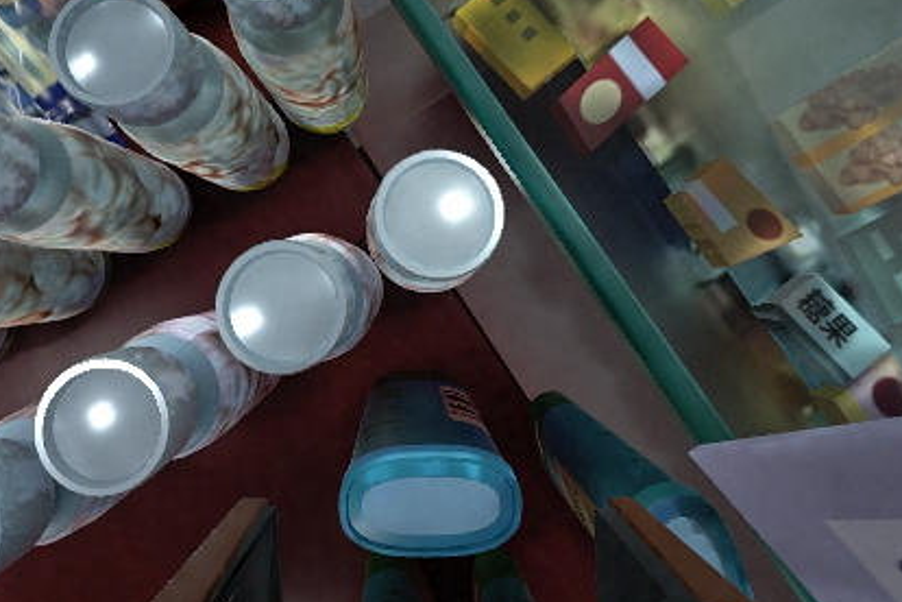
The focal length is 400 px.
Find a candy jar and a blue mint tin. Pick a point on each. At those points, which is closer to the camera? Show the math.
Candy jar: at (83, 212), depth: about 11.2 cm
Blue mint tin: at (449, 470), depth: about 8.9 cm
Depths: 8.9 < 11.2
Answer: blue mint tin
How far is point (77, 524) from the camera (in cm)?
10.3
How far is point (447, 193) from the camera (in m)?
0.088
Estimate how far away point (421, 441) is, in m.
0.096
